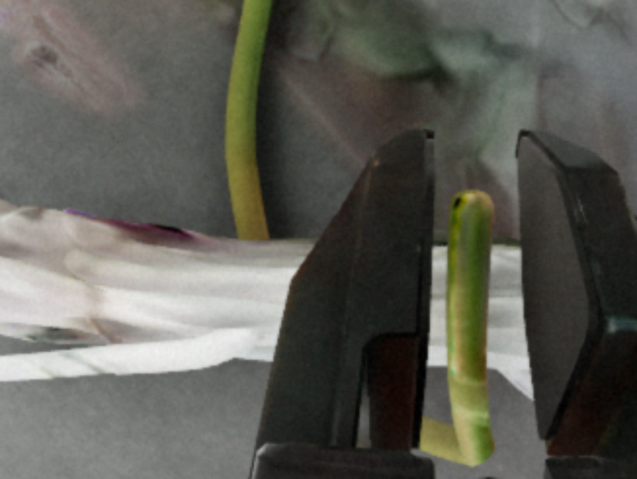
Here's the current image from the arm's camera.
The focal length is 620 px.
(1) what is distance of the spot at (x=221, y=323) to the camera
(Unit: cm)
Solution: 11
(2) what is distance of the spot at (x=569, y=309) to the camera
(Unit: cm)
Solution: 6
(3) what is distance of the spot at (x=409, y=155) to the camera
(Unit: cm)
Solution: 8
(4) what is distance of the spot at (x=458, y=225) to the camera
(Unit: cm)
Solution: 9
(5) what is distance of the spot at (x=180, y=272) to the camera
(Unit: cm)
Solution: 12
(6) what is distance of the spot at (x=571, y=255) to the camera
(Unit: cm)
Solution: 6
(7) i need the depth for the spot at (x=280, y=290)
(Unit: cm)
Solution: 11
(8) Distance, the spot at (x=280, y=290) to the spot at (x=569, y=309)? (Unit: cm)
Solution: 6
